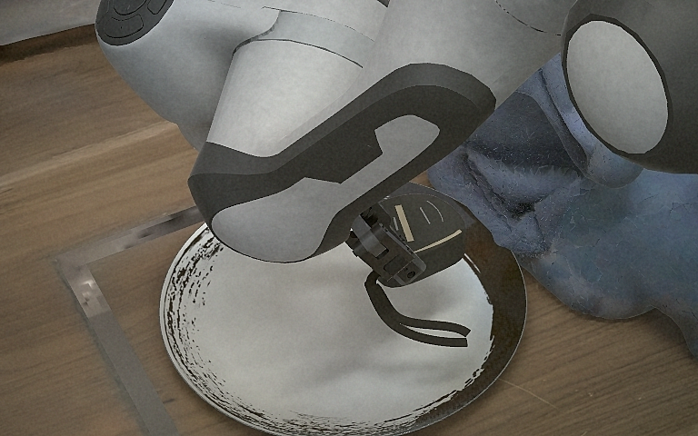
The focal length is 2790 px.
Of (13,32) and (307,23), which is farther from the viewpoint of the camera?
(13,32)

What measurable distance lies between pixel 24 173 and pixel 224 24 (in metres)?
0.49

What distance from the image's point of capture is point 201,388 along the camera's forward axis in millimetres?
1927

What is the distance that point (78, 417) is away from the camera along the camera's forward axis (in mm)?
1933

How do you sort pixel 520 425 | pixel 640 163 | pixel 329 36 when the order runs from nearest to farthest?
pixel 640 163 → pixel 329 36 → pixel 520 425

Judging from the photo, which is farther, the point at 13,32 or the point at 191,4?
the point at 13,32

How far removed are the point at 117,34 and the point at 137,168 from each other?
17.49 inches

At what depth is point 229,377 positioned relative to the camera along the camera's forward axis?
76.63 inches

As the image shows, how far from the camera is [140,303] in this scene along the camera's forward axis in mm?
2007

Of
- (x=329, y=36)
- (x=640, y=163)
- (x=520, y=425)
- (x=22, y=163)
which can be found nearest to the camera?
(x=640, y=163)

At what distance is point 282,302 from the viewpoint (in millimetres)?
1999

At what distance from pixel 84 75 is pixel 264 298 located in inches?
11.28

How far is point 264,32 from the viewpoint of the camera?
165.0 cm

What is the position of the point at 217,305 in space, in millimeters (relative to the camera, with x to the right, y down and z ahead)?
(-94, 63, 1997)

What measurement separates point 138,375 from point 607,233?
34.4 centimetres

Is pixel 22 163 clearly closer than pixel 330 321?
No

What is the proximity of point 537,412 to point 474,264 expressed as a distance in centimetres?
14.1

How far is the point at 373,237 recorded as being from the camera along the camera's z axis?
182.1cm

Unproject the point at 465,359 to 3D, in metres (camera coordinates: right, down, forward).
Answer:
(0.082, 0.099, 1.952)

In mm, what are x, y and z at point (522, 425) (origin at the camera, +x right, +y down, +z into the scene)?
(119, 142, 1915)

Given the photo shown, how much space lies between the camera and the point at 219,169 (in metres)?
1.62

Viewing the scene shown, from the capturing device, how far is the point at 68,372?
1.96m

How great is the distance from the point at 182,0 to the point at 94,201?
17.79 inches
